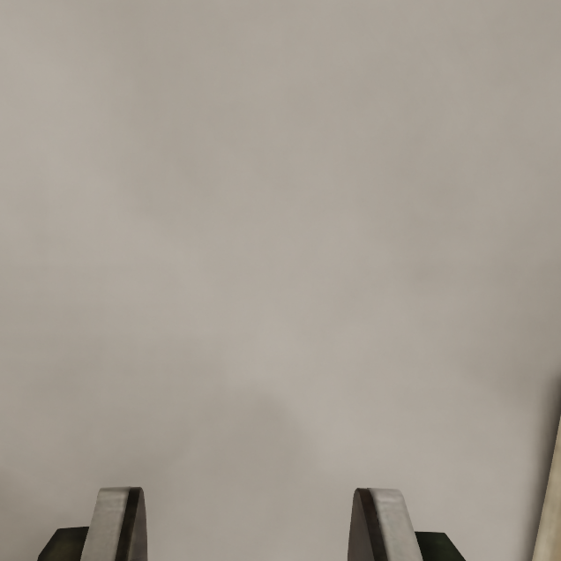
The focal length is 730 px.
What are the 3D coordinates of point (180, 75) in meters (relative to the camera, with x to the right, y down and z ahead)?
(-0.017, -0.036, 0.124)

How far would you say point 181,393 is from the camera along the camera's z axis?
0.159 m

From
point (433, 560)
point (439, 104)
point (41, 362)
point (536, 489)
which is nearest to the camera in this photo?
point (433, 560)

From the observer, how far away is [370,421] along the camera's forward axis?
166mm

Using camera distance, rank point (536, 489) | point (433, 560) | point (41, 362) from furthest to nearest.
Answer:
point (536, 489)
point (41, 362)
point (433, 560)

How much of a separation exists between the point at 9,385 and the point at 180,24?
85 millimetres

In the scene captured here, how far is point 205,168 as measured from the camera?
133 mm

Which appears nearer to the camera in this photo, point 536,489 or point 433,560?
point 433,560

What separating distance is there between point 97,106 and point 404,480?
0.361 feet

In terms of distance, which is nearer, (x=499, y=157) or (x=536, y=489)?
(x=499, y=157)

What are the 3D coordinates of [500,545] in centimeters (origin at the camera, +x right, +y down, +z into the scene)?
(5.4, 6.5, 18.8)

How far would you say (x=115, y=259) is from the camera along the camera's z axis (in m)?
0.141

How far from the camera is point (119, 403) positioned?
0.521 ft

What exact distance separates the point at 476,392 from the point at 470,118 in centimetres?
6.2

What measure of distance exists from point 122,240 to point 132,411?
1.65 inches

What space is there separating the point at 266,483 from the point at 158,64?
0.100 meters

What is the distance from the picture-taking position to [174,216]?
0.452 ft

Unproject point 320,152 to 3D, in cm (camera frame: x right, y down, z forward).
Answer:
(0.7, -2.4, 13.3)

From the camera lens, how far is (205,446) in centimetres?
16.6

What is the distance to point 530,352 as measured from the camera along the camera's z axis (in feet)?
0.522

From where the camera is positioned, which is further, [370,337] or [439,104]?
[370,337]

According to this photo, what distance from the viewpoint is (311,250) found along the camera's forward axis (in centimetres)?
14.3
